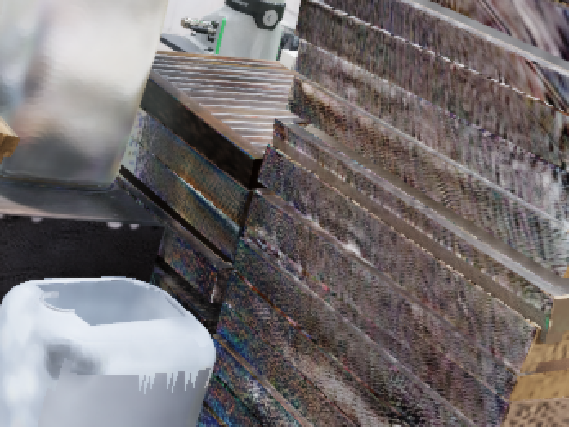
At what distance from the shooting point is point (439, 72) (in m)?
1.481

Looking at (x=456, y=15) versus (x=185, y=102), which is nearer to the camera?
(x=456, y=15)

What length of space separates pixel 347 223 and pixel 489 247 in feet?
0.784

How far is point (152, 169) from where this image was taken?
6.672 feet

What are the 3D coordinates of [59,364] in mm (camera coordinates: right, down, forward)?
(-287, 192, 1578)

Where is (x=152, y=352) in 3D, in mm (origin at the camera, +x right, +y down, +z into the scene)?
(-174, 184, 1645)

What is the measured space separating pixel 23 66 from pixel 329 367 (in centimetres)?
66.1

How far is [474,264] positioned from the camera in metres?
1.416

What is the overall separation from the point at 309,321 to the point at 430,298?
228 millimetres

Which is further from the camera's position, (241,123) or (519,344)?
(241,123)

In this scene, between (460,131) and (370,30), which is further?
(370,30)

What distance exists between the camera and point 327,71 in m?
1.665

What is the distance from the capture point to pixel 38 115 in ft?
6.209

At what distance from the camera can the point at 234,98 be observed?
208.5 centimetres

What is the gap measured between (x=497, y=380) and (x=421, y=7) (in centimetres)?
46.7

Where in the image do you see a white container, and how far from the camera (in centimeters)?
[128, 406], 164.2 centimeters

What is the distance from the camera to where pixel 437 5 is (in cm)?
155.5

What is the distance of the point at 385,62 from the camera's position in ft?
5.128
